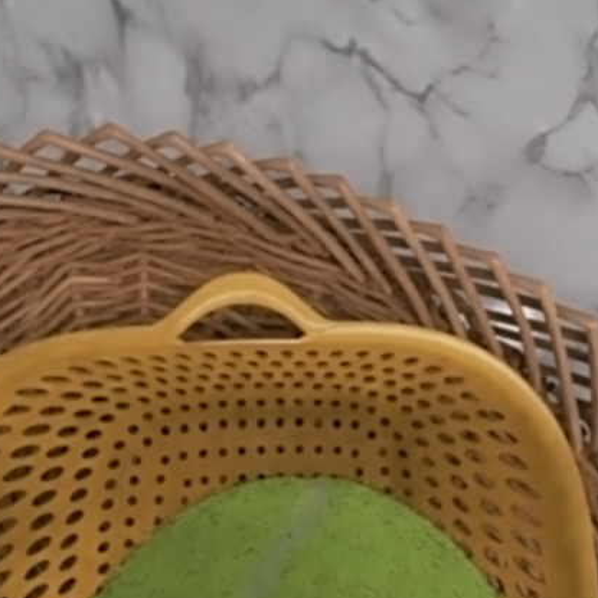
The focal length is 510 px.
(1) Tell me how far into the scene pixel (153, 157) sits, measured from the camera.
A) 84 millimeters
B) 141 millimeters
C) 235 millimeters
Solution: B
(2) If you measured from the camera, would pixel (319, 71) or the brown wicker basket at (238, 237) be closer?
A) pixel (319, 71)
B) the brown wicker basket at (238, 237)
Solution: B
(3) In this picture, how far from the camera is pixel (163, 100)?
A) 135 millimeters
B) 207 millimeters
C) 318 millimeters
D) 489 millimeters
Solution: B
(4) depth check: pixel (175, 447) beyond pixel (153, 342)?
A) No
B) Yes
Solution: B
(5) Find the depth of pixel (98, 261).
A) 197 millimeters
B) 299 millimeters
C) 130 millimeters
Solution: A
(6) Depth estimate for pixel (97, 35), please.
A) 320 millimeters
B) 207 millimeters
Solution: B
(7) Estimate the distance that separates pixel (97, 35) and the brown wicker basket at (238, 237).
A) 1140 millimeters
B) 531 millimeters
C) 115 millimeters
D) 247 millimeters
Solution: C
